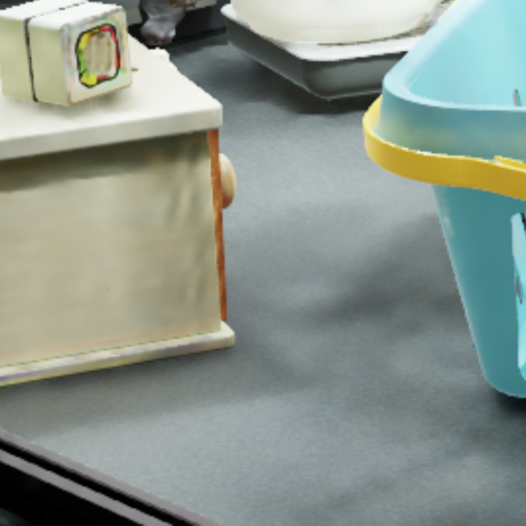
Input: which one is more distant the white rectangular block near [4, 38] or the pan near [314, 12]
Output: The pan is the farther one.
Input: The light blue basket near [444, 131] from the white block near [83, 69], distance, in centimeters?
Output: Roughly 17.9 cm.
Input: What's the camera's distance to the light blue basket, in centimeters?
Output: Approximately 104.8 cm.
